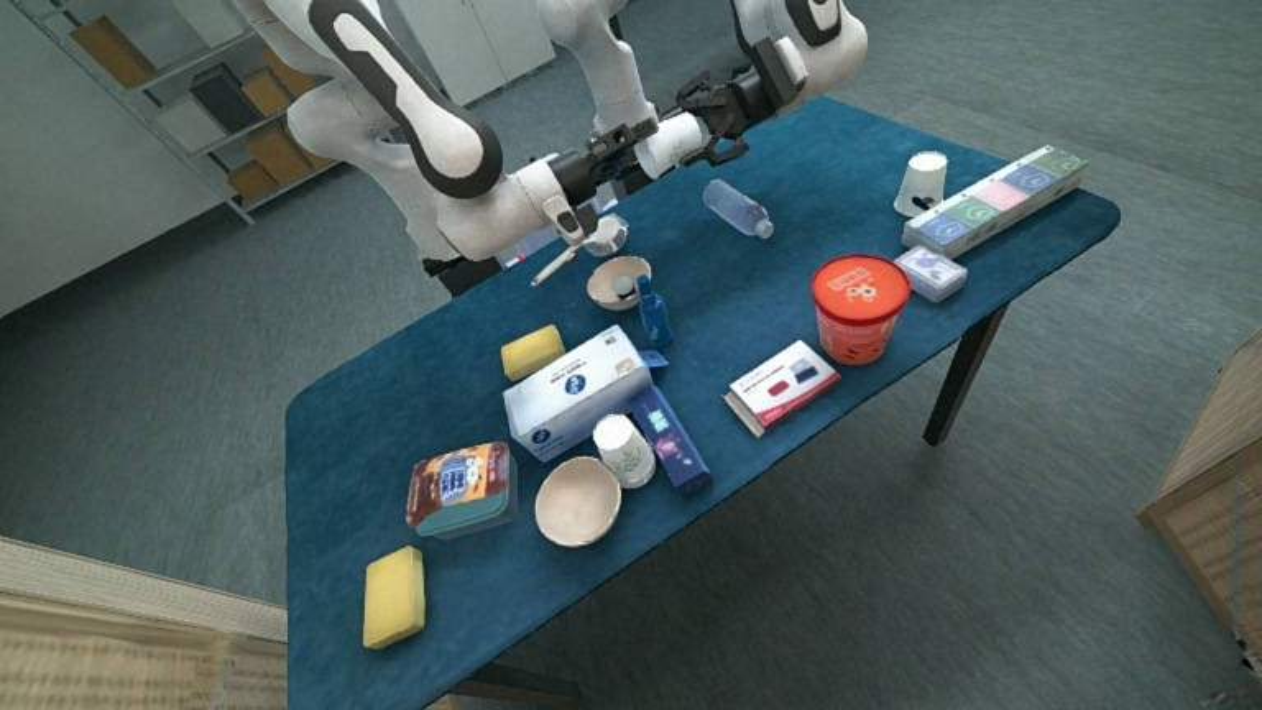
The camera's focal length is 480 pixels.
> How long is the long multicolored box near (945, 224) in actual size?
28.3 cm.
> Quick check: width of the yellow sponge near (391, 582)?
8.3 cm.
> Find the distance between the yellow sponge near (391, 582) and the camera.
66.2 cm.
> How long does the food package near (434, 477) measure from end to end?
16.2 cm.
